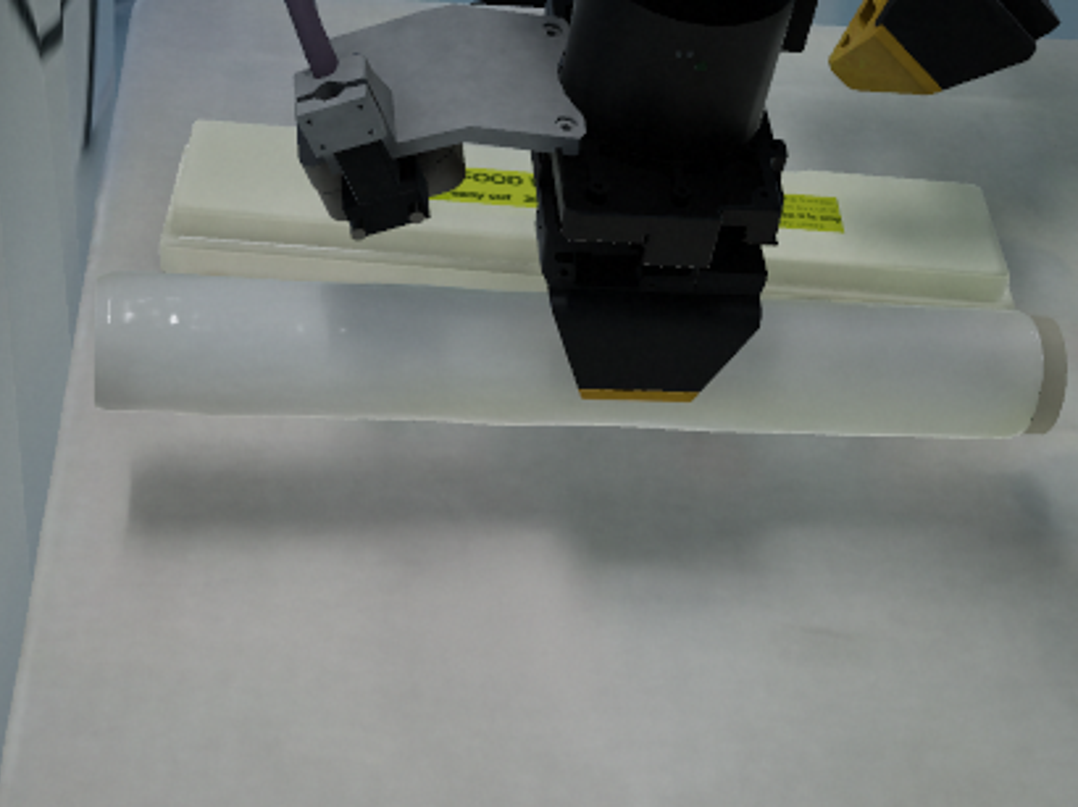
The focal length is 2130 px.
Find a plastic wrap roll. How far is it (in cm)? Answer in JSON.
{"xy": [377, 348], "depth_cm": 63.5}
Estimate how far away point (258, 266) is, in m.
0.806
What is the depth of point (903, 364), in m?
0.669
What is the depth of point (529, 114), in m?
0.568
